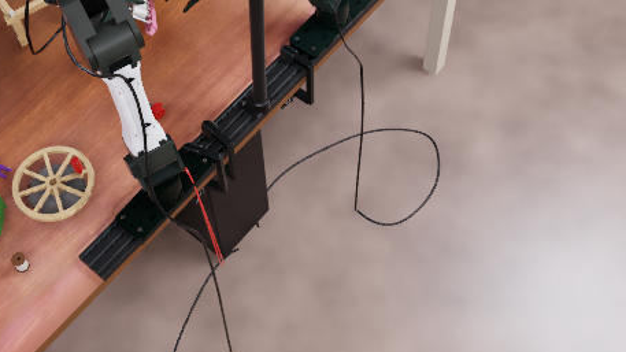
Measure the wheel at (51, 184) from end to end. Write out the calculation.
Physical size ≈ 15.3 cm
Opposite edges: (12, 184), (94, 184)
Size in pixels = 94 - 12 = 82 px
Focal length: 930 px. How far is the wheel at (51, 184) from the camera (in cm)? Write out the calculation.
Depth = focal length × physical size / size in pixels = 930 × 15.3 / 82 = 173.5 cm
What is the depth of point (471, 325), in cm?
224.4
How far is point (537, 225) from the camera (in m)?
2.37
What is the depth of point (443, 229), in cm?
239.1
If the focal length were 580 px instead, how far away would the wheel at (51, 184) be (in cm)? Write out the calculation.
Depth = focal length × physical size / size in pixels = 580 × 15.3 / 82 = 108.2 cm
